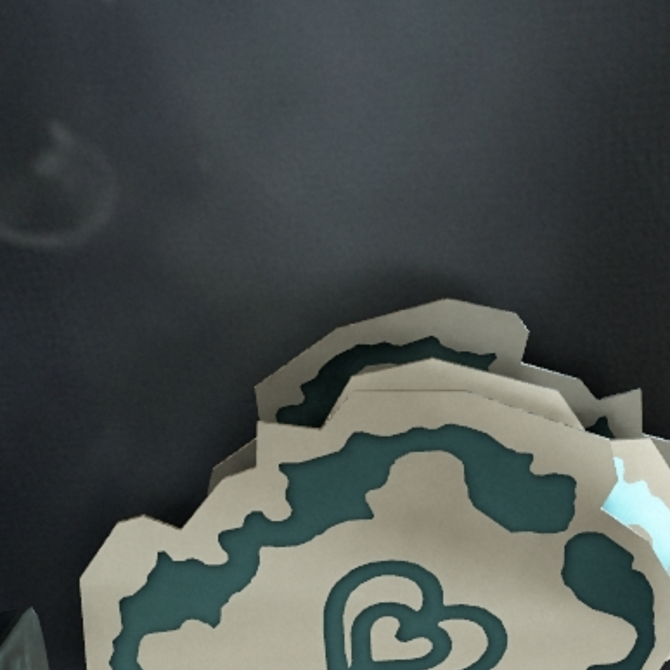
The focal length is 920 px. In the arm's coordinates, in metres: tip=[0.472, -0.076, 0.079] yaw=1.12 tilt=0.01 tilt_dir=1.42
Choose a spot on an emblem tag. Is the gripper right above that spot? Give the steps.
Emblem tag: pixel (532, 648)
Going straight down, the gripper lands at: (381, 614)
Offset right in the image ~ 0.017 m
Offset up in the image ~ -0.005 m
Image right, in the arm's axes = (cos(yaw), sin(yaw)) = (cos(1.12), sin(1.12)) = (0.436, 0.900)
Image up, in the arm's axes = (-sin(yaw), cos(yaw)) = (-0.900, 0.436)
Move = offset right * image right + offset up * image up = 0.017 * (0.436, 0.900) + (-0.005) * (-0.900, 0.436) = (0.012, 0.013) m
New position = tip + move = (0.472, -0.076) + (0.012, 0.013) = (0.484, -0.063) m
Length of the move = sqrt(0.012**2 + 0.013**2) = 0.018 m
Lined up (within 0.02 m)? 0.018 < 0.02, so yes
